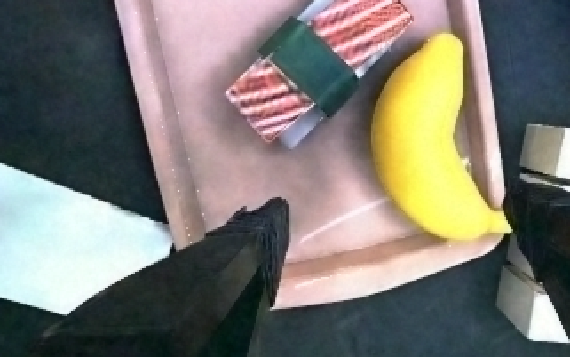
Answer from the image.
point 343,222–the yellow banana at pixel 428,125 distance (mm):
65
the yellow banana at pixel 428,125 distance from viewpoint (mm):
194
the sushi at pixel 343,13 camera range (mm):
188
